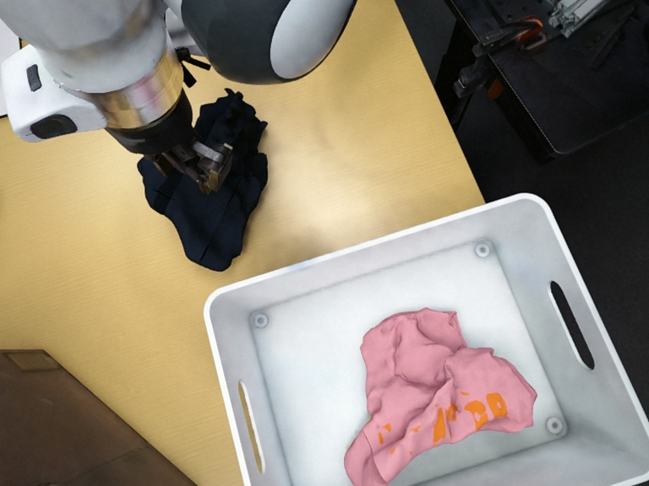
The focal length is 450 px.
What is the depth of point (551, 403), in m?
0.580
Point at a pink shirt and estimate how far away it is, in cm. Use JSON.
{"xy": [428, 398], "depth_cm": 51.4}
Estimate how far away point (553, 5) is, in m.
0.662
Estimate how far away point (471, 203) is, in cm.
65.1
